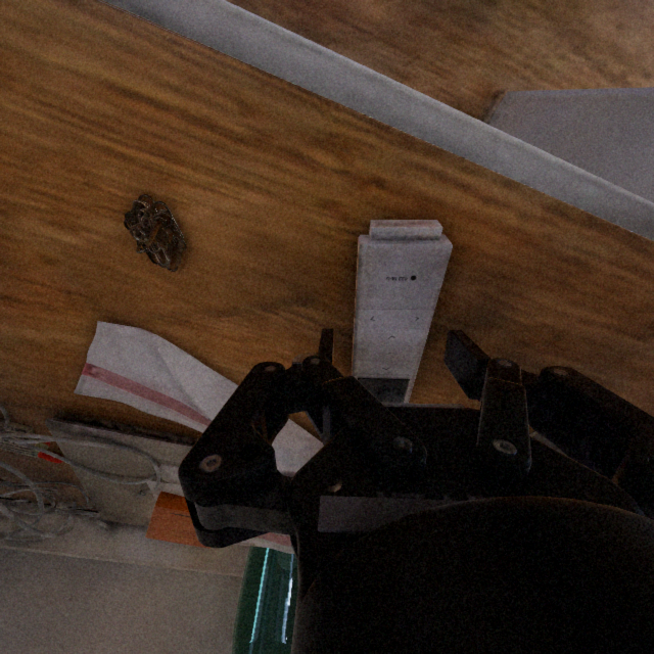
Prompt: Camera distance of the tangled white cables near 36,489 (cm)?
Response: about 32.3 cm

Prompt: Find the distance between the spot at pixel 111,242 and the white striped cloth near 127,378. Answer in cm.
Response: about 10.9 cm

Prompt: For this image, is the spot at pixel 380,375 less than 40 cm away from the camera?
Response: yes

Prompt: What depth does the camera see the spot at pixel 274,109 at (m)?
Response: about 0.110 m

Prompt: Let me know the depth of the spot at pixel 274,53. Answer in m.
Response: about 0.106 m

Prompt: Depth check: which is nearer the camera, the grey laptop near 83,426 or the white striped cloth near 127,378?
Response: the white striped cloth

